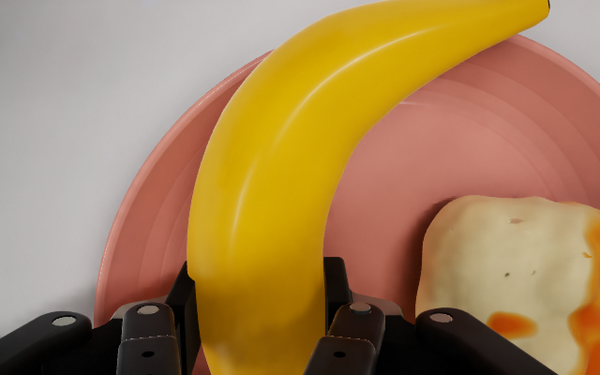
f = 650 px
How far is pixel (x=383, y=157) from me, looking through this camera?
Maybe 22.4 centimeters.
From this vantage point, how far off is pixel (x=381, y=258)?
23.2 centimeters.
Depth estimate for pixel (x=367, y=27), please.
Estimated at 15.9 centimeters.
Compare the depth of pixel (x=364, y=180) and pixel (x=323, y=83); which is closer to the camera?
Pixel (x=323, y=83) is nearer.
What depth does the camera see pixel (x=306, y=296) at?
Estimated at 17.7 centimeters.
